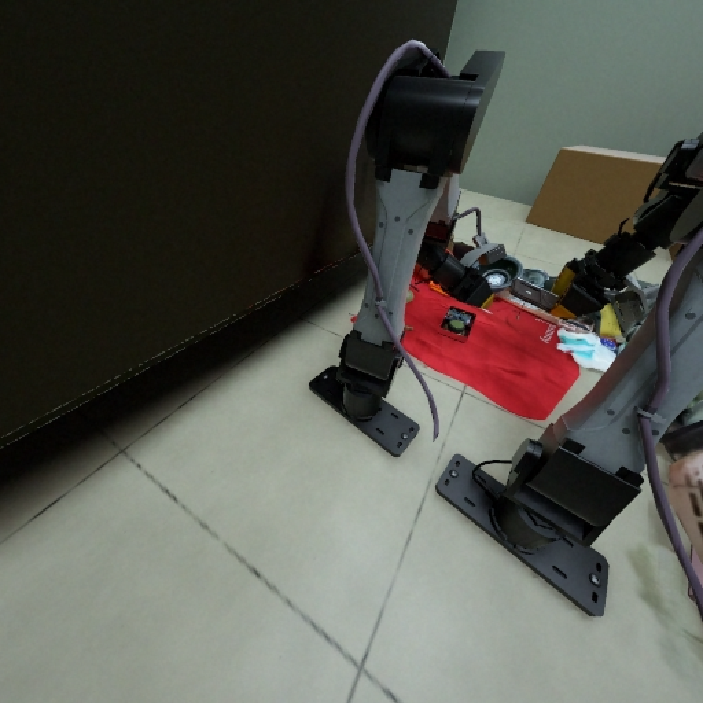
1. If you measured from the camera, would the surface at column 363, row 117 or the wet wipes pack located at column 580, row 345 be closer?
The surface at column 363, row 117
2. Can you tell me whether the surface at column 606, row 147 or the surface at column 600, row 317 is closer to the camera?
The surface at column 600, row 317
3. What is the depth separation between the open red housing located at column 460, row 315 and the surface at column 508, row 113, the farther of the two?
75.5 centimeters
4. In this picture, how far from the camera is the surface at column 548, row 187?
120.1 centimeters
